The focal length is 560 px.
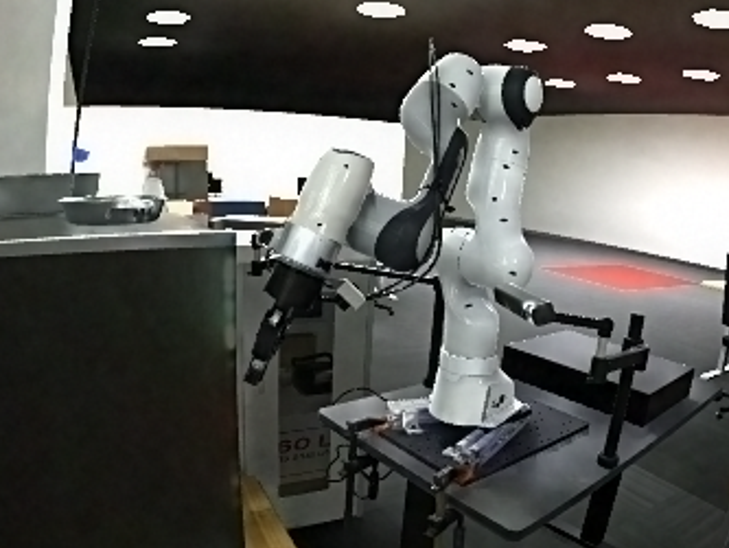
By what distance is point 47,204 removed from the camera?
67.8 centimetres

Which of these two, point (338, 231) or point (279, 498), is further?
point (279, 498)

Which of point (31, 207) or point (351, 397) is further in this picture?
point (351, 397)

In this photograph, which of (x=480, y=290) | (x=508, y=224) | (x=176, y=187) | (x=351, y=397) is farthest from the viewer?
(x=351, y=397)

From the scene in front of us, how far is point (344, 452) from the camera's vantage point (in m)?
1.950

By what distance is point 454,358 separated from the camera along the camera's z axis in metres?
1.092

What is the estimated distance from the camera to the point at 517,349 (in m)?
1.555

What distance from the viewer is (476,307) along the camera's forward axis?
108.9 cm

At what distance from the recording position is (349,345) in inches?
74.19

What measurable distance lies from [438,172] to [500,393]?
540 mm

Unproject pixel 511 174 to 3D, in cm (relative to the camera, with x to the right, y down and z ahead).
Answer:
(28.1, -19.3, 103.7)

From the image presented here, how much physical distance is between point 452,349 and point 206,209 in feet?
3.307

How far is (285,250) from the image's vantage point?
748 mm

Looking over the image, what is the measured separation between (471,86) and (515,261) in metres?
0.322

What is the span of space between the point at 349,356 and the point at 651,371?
0.985m

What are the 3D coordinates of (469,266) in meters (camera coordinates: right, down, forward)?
(0.200, -0.015, 1.050)

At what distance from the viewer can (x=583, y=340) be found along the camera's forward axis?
168.2 centimetres

